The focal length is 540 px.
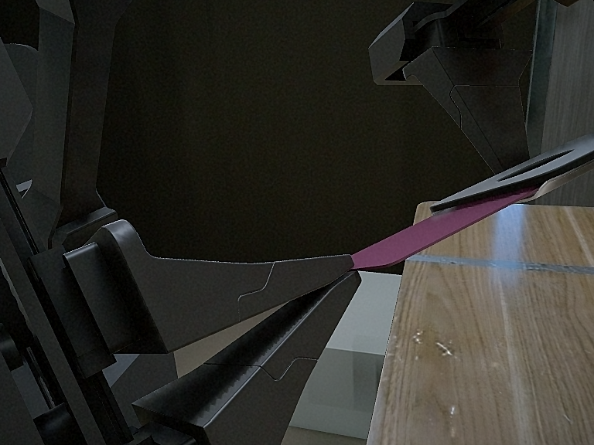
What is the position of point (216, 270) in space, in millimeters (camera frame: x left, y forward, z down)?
(18, 121, 11)

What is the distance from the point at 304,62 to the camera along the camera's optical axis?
2022mm

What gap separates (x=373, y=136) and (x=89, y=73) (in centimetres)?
176.0

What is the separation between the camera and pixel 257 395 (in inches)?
4.65

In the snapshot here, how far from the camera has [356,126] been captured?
2080 millimetres

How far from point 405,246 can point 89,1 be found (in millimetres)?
300

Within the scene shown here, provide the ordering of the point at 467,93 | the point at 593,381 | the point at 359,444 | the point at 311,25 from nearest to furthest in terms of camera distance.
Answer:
the point at 467,93, the point at 593,381, the point at 359,444, the point at 311,25

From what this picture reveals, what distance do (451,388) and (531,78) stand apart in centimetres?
172.7

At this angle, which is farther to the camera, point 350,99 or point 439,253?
point 350,99

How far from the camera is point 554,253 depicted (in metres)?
0.673

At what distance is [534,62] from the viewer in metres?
1.874

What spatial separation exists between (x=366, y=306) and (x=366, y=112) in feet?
2.588

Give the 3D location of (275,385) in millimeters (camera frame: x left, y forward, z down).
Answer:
(5, 123, 38)

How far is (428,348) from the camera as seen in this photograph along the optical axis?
19.93 inches

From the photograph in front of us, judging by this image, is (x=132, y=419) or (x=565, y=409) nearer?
(x=565, y=409)

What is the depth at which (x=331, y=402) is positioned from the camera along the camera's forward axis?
153.7 centimetres

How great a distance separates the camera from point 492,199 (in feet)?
0.597

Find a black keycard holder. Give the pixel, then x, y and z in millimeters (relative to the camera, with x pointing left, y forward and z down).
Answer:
[556,164], at (-82, 169, -18)
